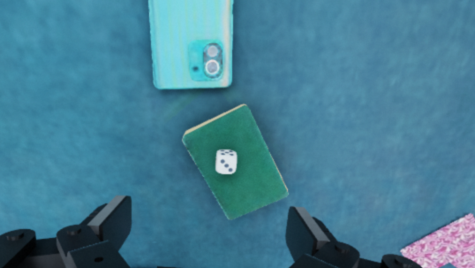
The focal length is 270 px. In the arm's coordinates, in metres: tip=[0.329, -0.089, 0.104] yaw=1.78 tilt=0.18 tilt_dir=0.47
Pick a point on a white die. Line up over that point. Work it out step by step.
White die: pixel (222, 164)
Spot straight below the gripper: (208, 147)
Error right in the image ≈ 0.012 m
Error up in the image ≈ -0.009 m
Image right, in the arm's axes = (cos(yaw), sin(yaw)) = (cos(1.78), sin(1.78)) = (-0.208, 0.978)
Image up, in the arm's axes = (-sin(yaw), cos(yaw)) = (-0.978, -0.208)
Move = error right × image right + error up × image up = 0.012 × (-0.208, 0.978) + (-0.009) × (-0.978, -0.208) = (0.006, 0.014) m
Goal = tip + move = (0.329, -0.089) + (0.006, 0.014) = (0.335, -0.075) m
Length of the move = √(0.006² + 0.014²) = 0.015 m
Lined up to begin with (within 0.02 m)? 0.015 < 0.02, so yes
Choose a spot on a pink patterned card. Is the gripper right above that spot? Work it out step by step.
Pink patterned card: pixel (424, 255)
Spot straight below the gripper: (208, 147)
Error right in the image ≈ 0.272 m
Error up in the image ≈ -0.136 m
Image right, in the arm's axes = (cos(yaw), sin(yaw)) = (cos(1.78), sin(1.78)) = (-0.208, 0.978)
Image up, in the arm's axes = (-sin(yaw), cos(yaw)) = (-0.978, -0.208)
Move = error right × image right + error up × image up = 0.272 × (-0.208, 0.978) + (-0.136) × (-0.978, -0.208) = (0.076, 0.294) m
Goal = tip + move = (0.329, -0.089) + (0.076, 0.294) = (0.405, 0.205) m
Length of the move = √(0.076² + 0.294²) = 0.304 m
Lined up (within 0.02 m)? 0.304 ≥ 0.02, so no
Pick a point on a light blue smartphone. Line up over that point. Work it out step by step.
Light blue smartphone: pixel (186, 19)
Spot straight below the gripper: (208, 147)
Error right in the image ≈ -0.024 m
Error up in the image ≈ 0.105 m
Image right, in the arm's axes = (cos(yaw), sin(yaw)) = (cos(1.78), sin(1.78)) = (-0.208, 0.978)
Image up, in the arm's axes = (-sin(yaw), cos(yaw)) = (-0.978, -0.208)
Move = error right × image right + error up × image up = -0.024 × (-0.208, 0.978) + 0.105 × (-0.978, -0.208) = (-0.098, -0.045) m
Goal = tip + move = (0.329, -0.089) + (-0.098, -0.045) = (0.231, -0.134) m
Length of the move = √((-0.098)² + (-0.045)²) = 0.108 m
Lined up to begin with (within 0.02 m)? 0.108 ≥ 0.02, so no
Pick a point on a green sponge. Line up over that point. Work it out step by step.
Green sponge: pixel (245, 187)
Spot straight below the gripper: (208, 147)
Error right in the image ≈ 0.040 m
Error up in the image ≈ -0.040 m
Image right, in the arm's axes = (cos(yaw), sin(yaw)) = (cos(1.78), sin(1.78)) = (-0.208, 0.978)
Image up, in the arm's axes = (-sin(yaw), cos(yaw)) = (-0.978, -0.208)
Move = error right × image right + error up × image up = 0.040 × (-0.208, 0.978) + (-0.040) × (-0.978, -0.208) = (0.031, 0.047) m
Goal = tip + move = (0.329, -0.089) + (0.031, 0.047) = (0.360, -0.042) m
Length of the move = √(0.031² + 0.047²) = 0.056 m
Lined up to begin with (within 0.02 m)? 0.056 ≥ 0.02, so no
